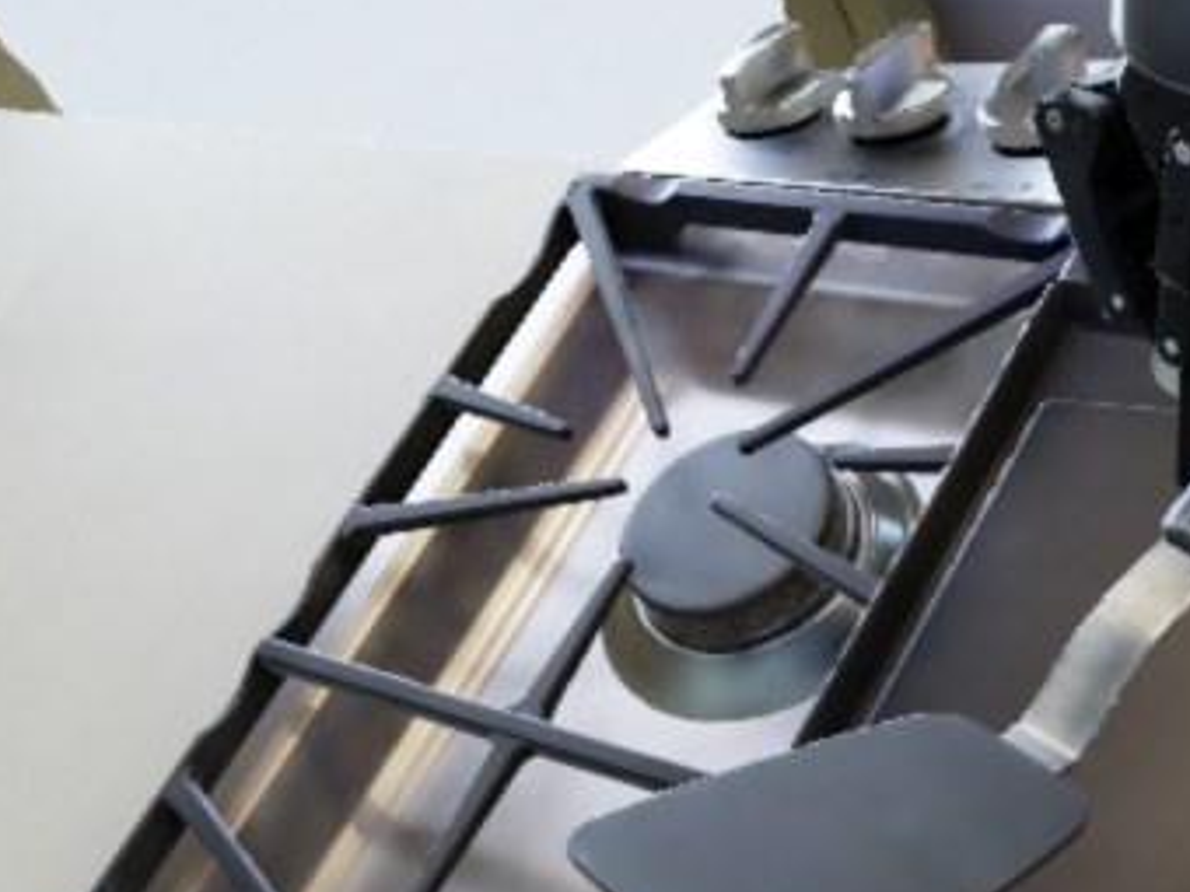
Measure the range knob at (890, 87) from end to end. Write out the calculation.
Real span: about 4.8 cm
Edge pixels: (833, 108), (937, 71)
Apparent span = sqrt((937 - 833)^2 + (108 - 71)^2) = 110 px
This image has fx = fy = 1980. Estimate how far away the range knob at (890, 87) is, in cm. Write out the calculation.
Distance = focal length * real span / apparent span = 1980 * 4.8 / 110 = 86.4 cm
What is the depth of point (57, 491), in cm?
96.9
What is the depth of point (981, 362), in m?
0.779
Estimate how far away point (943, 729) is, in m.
0.506
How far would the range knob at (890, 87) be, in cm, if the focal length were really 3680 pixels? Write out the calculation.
Distance = focal length * real span / apparent span = 3680 * 4.8 / 110 = 160.6 cm
